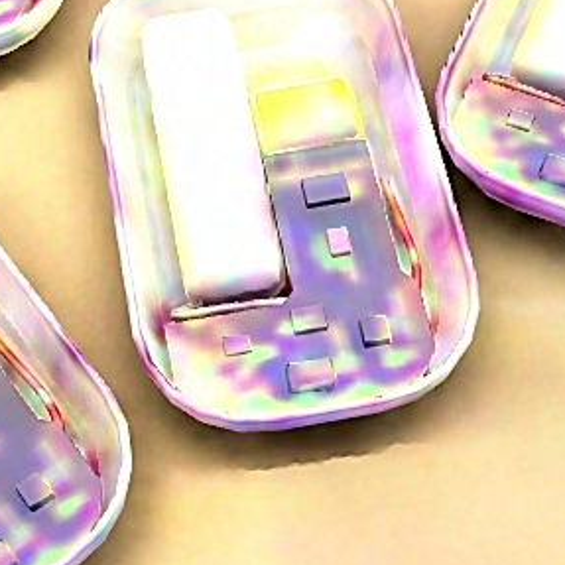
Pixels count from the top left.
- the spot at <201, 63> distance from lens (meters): 0.245
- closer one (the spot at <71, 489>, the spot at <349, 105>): spot at <71, 489>
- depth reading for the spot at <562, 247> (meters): 0.240
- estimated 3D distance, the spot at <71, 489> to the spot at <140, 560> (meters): 0.017
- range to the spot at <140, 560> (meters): 0.214
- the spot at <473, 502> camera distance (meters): 0.217
